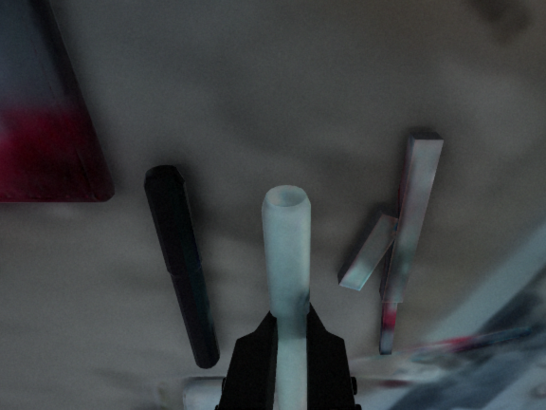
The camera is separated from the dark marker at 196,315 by 17.7 cm.
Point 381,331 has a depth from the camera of 19.2 cm.
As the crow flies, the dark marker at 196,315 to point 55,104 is 11.3 cm.
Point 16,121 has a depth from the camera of 12.9 cm.
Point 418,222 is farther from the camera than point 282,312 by 2.1 cm.
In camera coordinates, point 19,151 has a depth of 13.6 cm.
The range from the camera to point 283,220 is 9.9 cm.
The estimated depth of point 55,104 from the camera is 12.5 cm.
